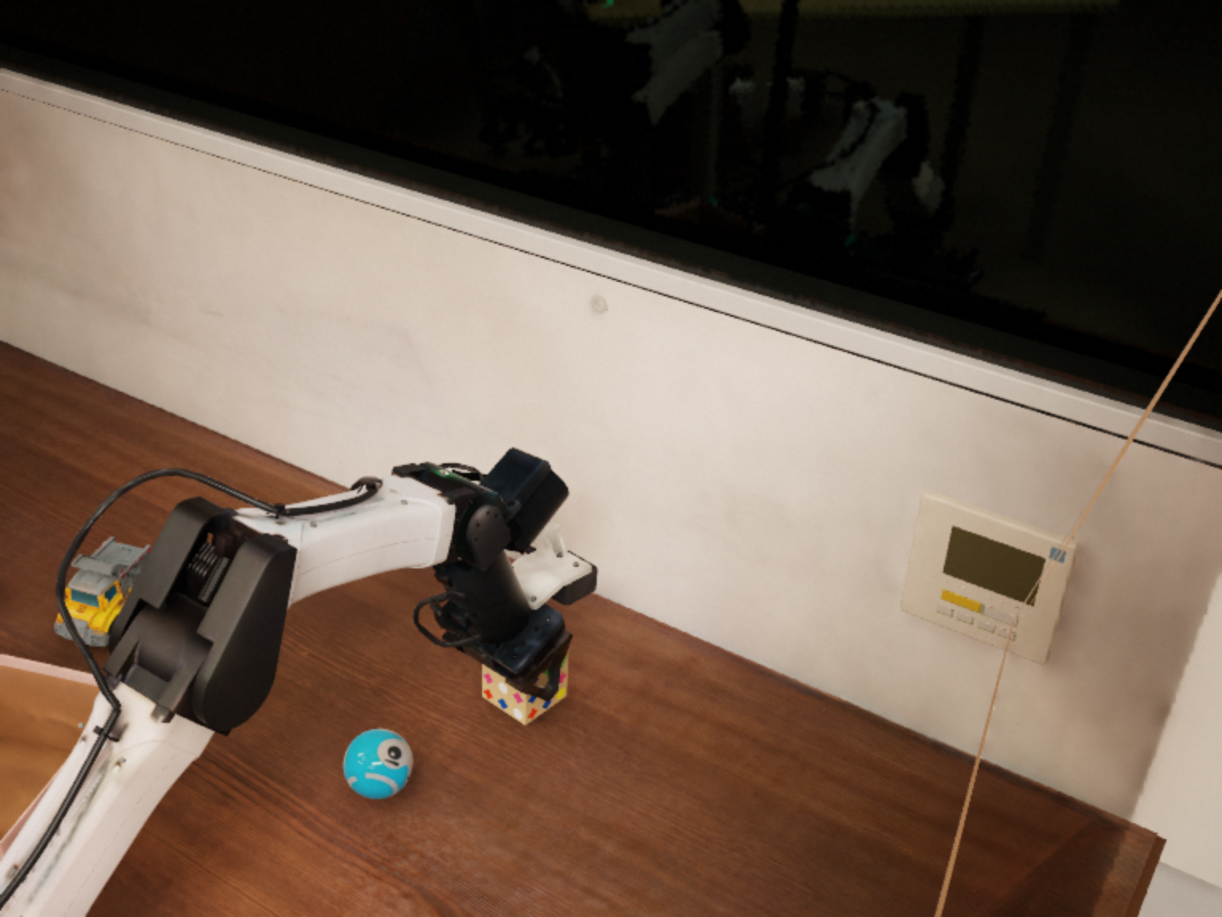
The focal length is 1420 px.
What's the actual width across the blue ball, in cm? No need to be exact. 6
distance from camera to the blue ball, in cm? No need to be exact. 119
